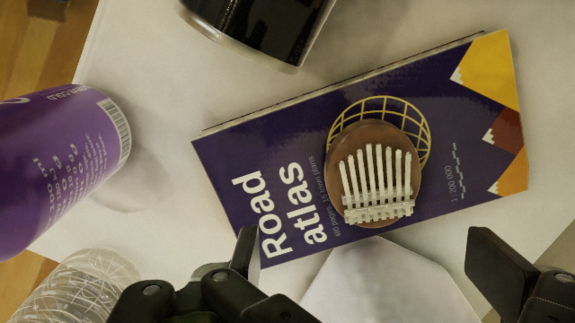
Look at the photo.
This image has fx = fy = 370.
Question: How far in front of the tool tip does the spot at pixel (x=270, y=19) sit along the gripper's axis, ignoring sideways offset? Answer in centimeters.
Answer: 0.9 cm

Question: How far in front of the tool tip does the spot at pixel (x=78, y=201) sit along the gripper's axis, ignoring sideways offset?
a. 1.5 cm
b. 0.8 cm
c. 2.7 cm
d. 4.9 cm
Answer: c

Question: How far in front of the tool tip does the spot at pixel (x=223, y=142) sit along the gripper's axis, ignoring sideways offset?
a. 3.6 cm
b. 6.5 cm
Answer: b

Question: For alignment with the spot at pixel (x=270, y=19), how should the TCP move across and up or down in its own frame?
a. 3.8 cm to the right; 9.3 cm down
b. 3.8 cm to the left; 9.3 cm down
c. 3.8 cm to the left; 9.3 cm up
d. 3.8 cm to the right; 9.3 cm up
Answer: c

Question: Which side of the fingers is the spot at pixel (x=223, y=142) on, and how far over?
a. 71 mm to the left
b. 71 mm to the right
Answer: a

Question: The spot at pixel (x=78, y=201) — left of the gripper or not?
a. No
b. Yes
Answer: b

